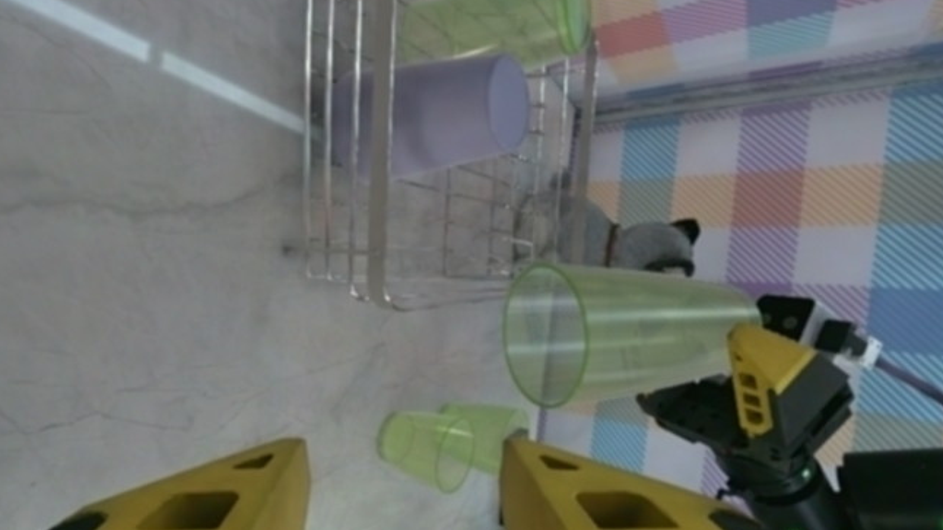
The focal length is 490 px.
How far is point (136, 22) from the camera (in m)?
0.281
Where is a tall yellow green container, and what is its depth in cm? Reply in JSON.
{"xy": [562, 311], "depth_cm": 33.0}
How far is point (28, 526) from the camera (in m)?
0.262
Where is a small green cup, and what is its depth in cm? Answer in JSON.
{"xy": [426, 457], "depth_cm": 45.4}
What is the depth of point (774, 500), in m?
0.352
